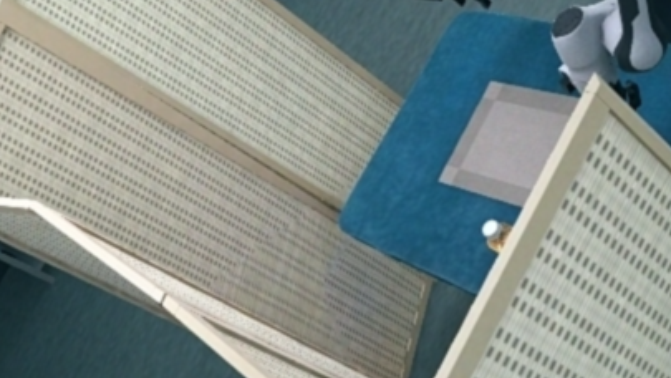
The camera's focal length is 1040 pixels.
Q: Work out which of pixel (239, 30) and pixel (633, 60) is closer to the camera.
(A) pixel (633, 60) (B) pixel (239, 30)
A: A
Q: Work out which of pixel (400, 100) and pixel (496, 82) is closer to the camera.
(A) pixel (400, 100) (B) pixel (496, 82)
A: B
Q: Work out which of pixel (100, 87) and pixel (338, 352) is closer to the camera.
(A) pixel (100, 87) (B) pixel (338, 352)
A: A
Q: How much distance separates the camera from pixel (363, 110)?
(A) 2.01 m (B) 3.30 m
A: B
